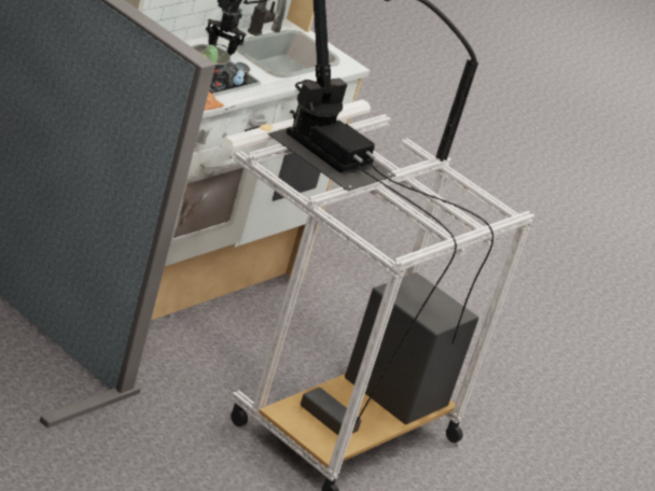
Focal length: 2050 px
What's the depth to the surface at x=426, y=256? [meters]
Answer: 4.31
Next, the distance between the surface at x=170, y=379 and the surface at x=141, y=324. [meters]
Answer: 0.26
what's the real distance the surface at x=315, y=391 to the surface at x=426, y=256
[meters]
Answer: 0.55
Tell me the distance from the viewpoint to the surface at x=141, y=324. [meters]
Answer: 4.60
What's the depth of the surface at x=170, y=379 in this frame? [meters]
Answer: 4.81
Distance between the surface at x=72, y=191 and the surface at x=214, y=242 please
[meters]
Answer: 0.43
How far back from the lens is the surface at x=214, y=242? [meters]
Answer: 4.91
